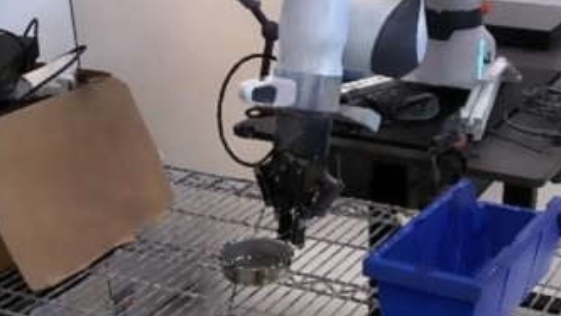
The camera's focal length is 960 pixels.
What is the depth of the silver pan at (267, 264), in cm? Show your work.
Actual size ≈ 9.0 cm
Edge pixels: (221, 263), (292, 259)
Apparent size = √((292 − 221)² + (263 − 259)²) = 71 px
Depth = focal length × actual size ÷ apparent size = 960 × 9.0 ÷ 71 = 121.7 cm
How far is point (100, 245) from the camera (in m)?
1.37
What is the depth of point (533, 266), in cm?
120.8
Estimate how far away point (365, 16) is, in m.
1.25
